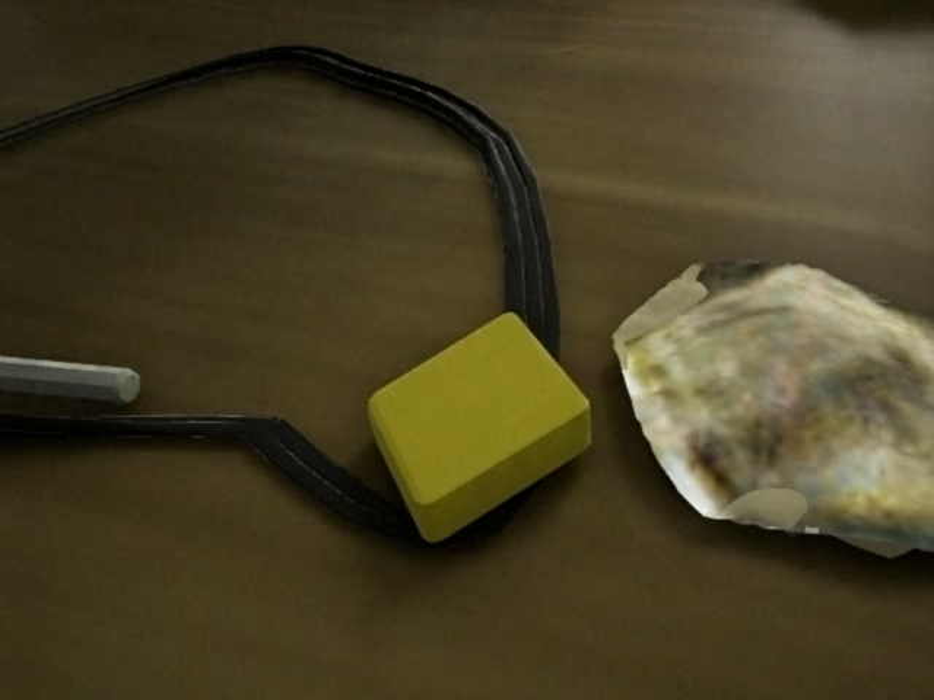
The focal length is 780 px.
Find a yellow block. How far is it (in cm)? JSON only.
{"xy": [505, 382], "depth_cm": 14.2}
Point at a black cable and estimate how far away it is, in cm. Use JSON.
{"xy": [549, 339], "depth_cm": 16.7}
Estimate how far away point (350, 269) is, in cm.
19.3
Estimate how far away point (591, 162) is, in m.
0.229
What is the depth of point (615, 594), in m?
0.122
